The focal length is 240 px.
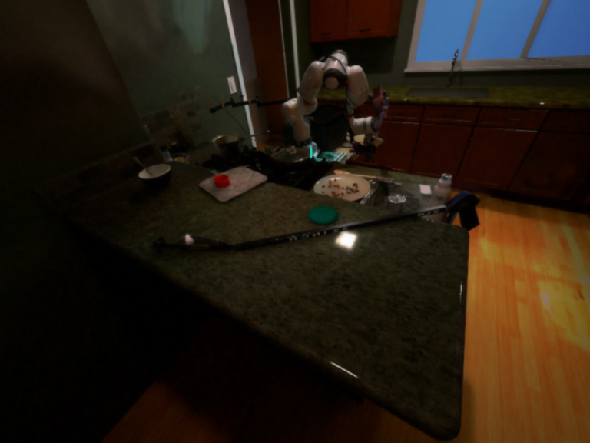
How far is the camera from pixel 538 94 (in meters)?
2.02

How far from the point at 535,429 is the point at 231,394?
1463mm

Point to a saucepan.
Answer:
(225, 148)

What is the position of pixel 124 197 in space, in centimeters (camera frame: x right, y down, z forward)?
(-64.8, -9.2, 90.2)

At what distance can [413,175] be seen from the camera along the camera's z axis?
3.834ft

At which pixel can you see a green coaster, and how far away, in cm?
(327,216), 69.9 cm

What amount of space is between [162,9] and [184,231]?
150.2cm

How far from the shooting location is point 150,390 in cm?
135.8

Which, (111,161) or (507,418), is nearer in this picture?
(111,161)

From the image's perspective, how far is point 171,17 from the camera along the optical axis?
4.719 ft

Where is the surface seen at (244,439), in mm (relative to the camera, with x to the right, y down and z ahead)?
(-244, 1056, 1155)

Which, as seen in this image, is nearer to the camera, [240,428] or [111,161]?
[111,161]

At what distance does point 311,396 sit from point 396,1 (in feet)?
10.65

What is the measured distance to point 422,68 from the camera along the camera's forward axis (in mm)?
2576

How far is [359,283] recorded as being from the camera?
0.52 metres

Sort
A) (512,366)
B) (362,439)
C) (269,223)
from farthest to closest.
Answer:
(512,366)
(362,439)
(269,223)

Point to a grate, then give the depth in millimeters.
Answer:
(270,175), 1186 millimeters

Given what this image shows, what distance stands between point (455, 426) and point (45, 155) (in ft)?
3.99

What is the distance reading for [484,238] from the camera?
6.653 ft

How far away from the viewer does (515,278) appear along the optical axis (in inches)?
67.08
